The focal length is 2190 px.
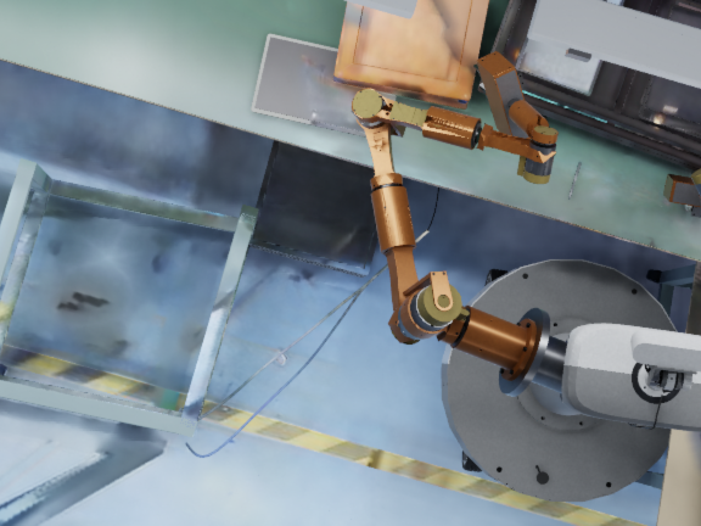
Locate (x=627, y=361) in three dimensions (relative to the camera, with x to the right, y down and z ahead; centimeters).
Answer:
(48.9, 17.3, 388.8)

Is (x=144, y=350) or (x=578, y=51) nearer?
(x=578, y=51)

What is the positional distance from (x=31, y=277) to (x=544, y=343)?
1.697 m

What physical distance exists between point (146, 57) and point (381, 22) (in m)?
0.486

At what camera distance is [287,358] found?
17.108 ft

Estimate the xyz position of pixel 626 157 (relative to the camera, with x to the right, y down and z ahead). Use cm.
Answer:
(56.6, -21.6, 452.1)

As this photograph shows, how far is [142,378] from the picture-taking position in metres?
5.194

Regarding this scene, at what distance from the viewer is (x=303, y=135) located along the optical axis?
14.724ft

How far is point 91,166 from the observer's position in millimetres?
5211

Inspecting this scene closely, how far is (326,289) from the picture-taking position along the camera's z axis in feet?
17.149

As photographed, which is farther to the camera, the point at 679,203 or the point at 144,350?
the point at 144,350

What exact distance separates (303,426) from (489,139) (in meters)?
1.437

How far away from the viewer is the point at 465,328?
392.9 cm

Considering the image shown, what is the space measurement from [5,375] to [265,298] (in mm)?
640

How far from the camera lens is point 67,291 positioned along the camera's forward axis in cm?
519.4

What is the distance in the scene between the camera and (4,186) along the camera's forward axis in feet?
17.053

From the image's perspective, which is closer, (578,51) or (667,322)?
(578,51)
